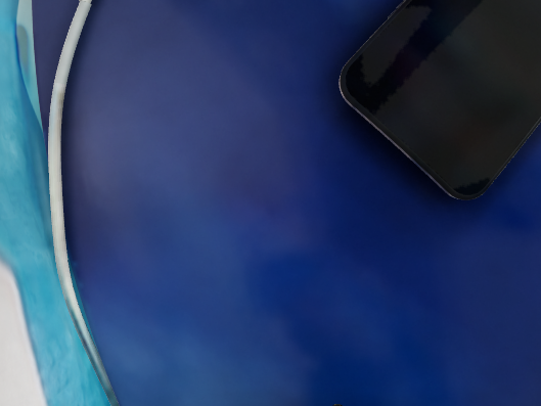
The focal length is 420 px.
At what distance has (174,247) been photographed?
0.18 meters

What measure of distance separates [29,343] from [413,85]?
0.18 metres

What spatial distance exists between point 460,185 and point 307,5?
97 millimetres

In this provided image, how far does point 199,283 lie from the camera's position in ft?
0.60

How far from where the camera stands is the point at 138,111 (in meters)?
0.18

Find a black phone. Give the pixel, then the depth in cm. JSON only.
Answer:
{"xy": [514, 43], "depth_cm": 13.7}

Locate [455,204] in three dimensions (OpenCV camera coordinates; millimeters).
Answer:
(76, 0, 160)

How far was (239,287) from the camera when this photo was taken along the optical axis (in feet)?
0.59

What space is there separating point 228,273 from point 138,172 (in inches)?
2.39

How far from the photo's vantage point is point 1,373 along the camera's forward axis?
129 mm

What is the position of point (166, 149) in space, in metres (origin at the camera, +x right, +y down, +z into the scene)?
(-0.046, -0.023, 0.180)

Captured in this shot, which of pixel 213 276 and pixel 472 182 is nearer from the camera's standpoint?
pixel 472 182

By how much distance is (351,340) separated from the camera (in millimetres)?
173

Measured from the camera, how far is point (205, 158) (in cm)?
17.7

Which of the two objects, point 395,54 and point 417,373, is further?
point 417,373

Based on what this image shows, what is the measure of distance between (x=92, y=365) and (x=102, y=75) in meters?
0.15

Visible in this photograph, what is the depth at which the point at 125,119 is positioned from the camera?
18.2 cm

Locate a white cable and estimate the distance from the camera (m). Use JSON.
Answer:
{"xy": [56, 174], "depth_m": 0.185}
